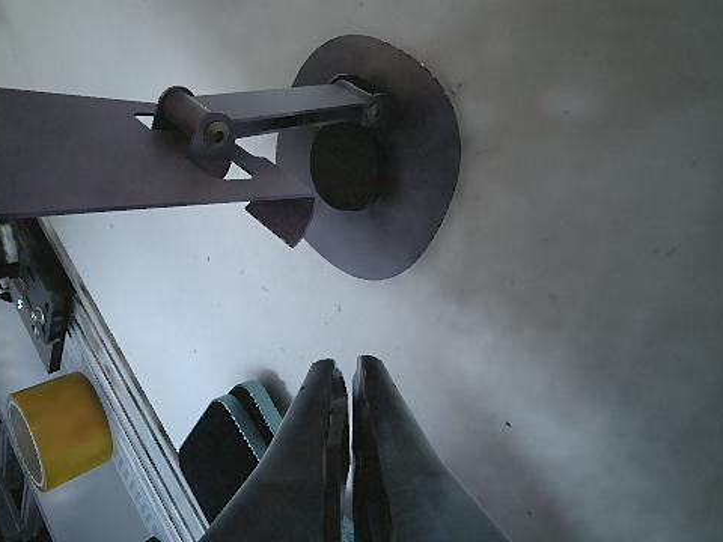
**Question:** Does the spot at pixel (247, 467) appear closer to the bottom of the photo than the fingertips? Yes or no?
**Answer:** Yes.

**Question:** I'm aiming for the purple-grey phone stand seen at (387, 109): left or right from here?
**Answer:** The purple-grey phone stand seen at (387, 109)? right.

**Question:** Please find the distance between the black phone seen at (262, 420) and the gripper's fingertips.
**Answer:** About 0.157 metres straight-line.

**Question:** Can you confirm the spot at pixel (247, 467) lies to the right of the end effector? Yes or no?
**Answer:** no

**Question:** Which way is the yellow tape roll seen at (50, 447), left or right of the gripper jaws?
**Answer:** Left, that's it.

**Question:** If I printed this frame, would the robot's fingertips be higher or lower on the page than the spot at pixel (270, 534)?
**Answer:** In the frame, the robot's fingertips appear higher than the spot at pixel (270, 534).

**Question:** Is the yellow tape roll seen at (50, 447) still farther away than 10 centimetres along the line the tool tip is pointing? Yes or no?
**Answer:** yes

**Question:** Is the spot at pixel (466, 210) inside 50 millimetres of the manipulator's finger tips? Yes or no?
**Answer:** no

